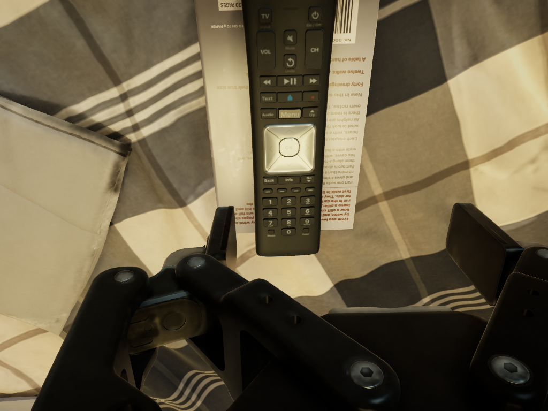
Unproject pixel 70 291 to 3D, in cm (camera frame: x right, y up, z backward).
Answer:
(-17.5, -7.4, -34.7)

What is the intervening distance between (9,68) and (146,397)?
0.928 ft

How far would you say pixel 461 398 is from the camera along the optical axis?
7.4 cm

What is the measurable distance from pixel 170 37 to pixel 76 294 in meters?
0.231

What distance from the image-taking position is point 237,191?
296 mm

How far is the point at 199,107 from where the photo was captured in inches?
11.42

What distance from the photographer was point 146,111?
28.1cm

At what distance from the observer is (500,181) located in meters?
0.344

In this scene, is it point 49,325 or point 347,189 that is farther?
point 49,325

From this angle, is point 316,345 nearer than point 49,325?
Yes

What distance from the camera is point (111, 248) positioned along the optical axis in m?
0.362

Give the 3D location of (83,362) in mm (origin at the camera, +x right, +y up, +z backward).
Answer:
(-37, -31, -79)

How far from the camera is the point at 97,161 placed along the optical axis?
0.934ft

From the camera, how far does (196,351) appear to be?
11.5 cm

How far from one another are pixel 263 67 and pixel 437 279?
11.15 inches

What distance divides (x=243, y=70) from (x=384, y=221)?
19.2 centimetres

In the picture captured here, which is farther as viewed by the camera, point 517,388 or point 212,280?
point 212,280
